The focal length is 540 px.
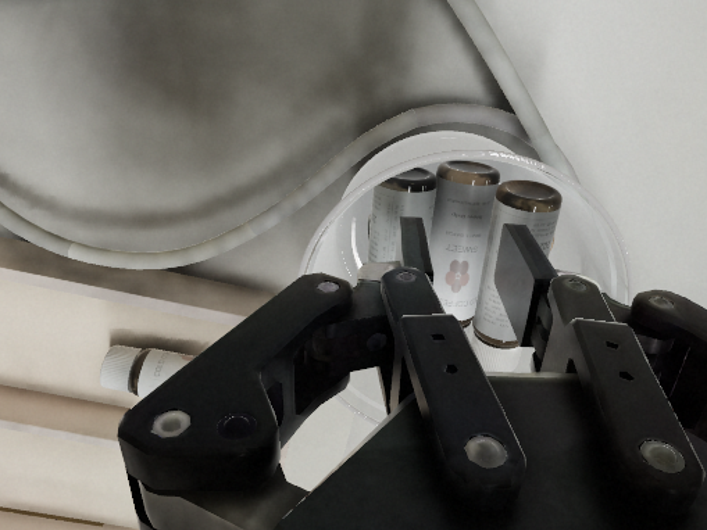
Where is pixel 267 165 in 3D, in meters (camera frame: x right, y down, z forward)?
(-0.037, -0.044, 0.240)

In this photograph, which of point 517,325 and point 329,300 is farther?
point 517,325

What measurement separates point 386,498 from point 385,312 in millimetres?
52

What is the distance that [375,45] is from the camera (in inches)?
8.46

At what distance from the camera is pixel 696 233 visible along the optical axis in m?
0.241

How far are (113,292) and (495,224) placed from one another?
0.165m

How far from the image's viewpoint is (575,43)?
209mm

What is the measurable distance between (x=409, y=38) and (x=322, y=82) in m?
0.039

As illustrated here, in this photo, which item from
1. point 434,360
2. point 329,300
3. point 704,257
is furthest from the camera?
point 704,257

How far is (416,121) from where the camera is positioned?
0.682 feet

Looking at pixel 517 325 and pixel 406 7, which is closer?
pixel 517 325

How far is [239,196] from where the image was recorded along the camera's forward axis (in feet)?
0.811

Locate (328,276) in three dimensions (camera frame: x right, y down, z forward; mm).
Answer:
(-6, 3, 125)

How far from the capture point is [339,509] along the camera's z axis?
7.4cm

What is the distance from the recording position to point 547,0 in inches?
8.01

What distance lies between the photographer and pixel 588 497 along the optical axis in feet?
0.248

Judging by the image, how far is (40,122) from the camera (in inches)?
9.37

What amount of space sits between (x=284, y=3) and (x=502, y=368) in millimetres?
168

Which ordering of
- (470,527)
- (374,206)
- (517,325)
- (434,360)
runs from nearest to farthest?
(470,527)
(434,360)
(517,325)
(374,206)

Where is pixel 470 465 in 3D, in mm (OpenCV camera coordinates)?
(16, 27, 72)

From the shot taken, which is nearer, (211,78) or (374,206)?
(374,206)

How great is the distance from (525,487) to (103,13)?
0.744 ft

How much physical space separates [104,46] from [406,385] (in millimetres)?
194
